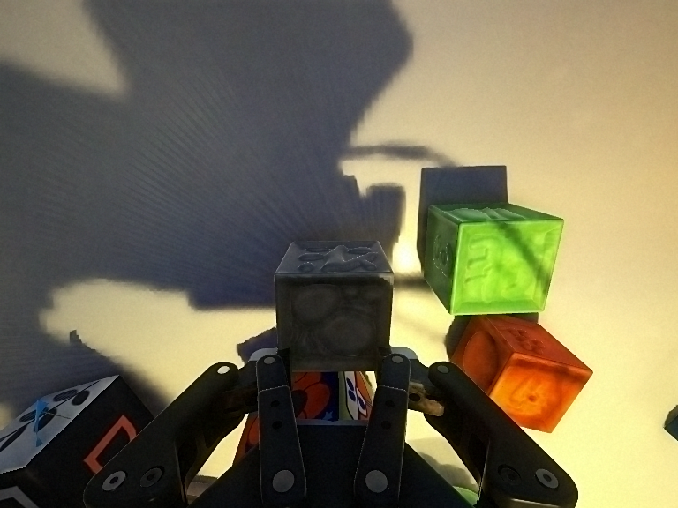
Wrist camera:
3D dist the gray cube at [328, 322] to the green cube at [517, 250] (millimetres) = 107
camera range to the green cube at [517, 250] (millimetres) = 157
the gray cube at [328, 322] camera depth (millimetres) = 140
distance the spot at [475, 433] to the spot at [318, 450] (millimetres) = 56
